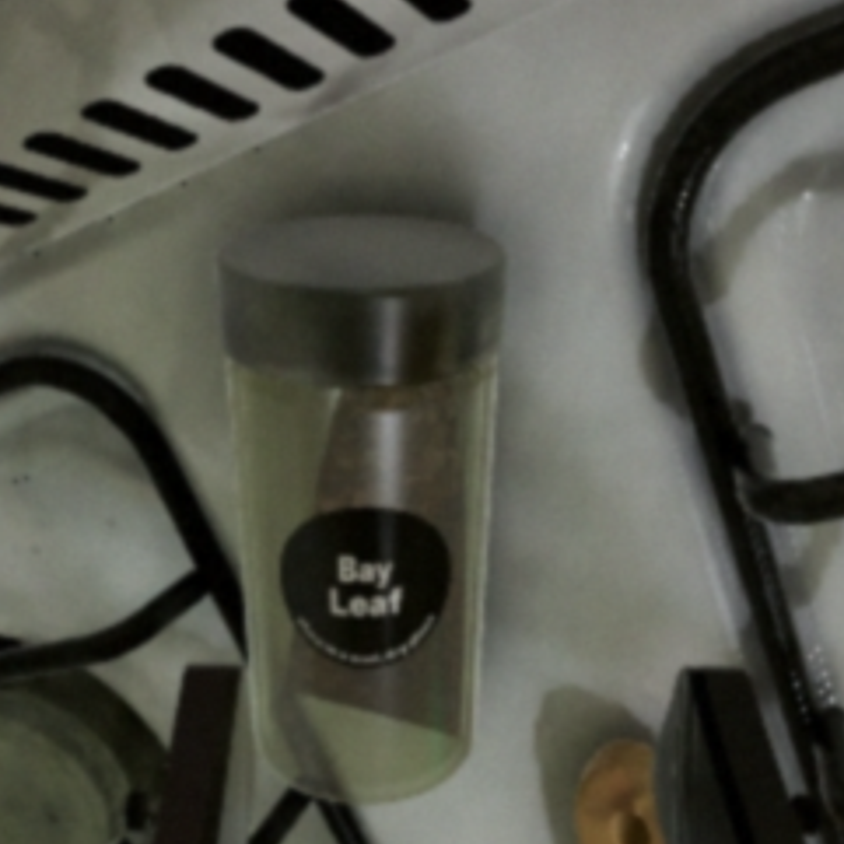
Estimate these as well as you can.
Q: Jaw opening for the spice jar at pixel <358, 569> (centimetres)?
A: 4.0 cm
